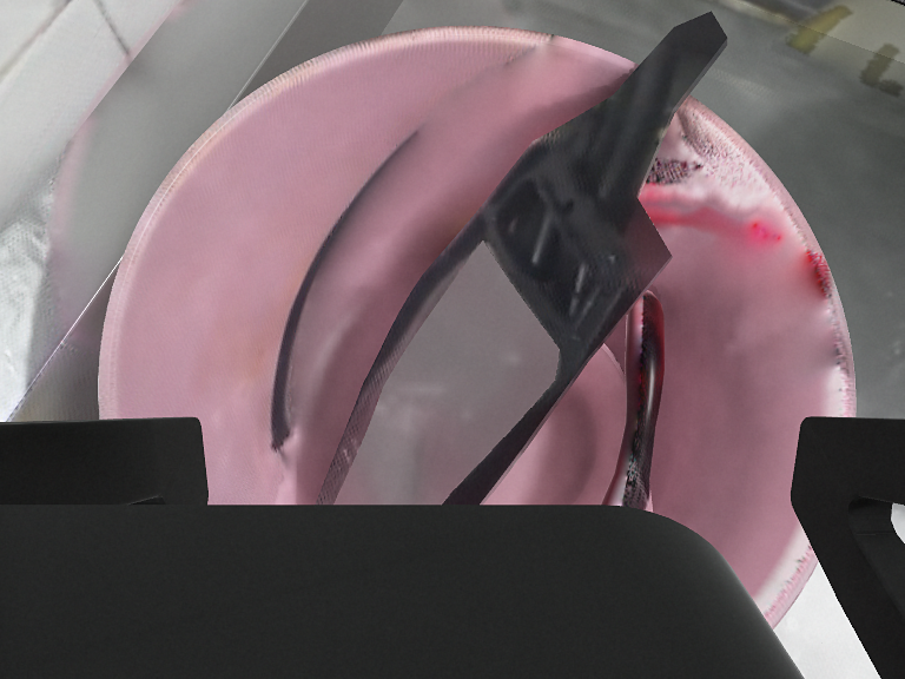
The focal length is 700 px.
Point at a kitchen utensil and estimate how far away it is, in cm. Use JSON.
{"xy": [404, 446], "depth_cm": 32.3}
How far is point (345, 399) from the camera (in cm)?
39.6
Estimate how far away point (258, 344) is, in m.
0.36
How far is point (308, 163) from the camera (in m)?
0.33
